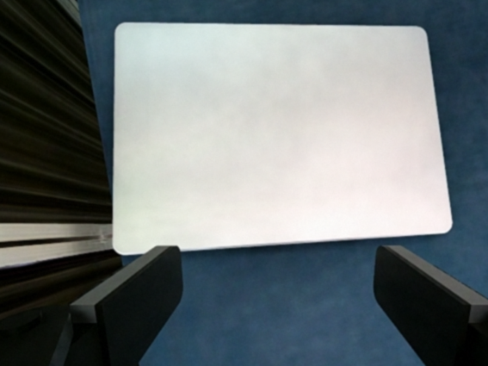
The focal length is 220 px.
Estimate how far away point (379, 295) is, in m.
0.080
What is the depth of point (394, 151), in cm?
20.4
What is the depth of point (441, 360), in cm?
5.0
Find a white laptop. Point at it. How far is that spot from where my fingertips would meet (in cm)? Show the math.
Where the fingertips would meet: at (278, 268), depth ≈ 8.5 cm
White laptop: at (220, 99), depth ≈ 19.7 cm
Ahead = object depth - fingertip depth = 19.7 - 8.5 = 11.2 cm
Right of the fingertips ≈ -4.8 cm
Down from the fingertips ≈ -11.7 cm
Total distance = √(ahead² + right² + down²) = √(11.2² + (-4.8)² + (-11.7)²) = 16.9 cm
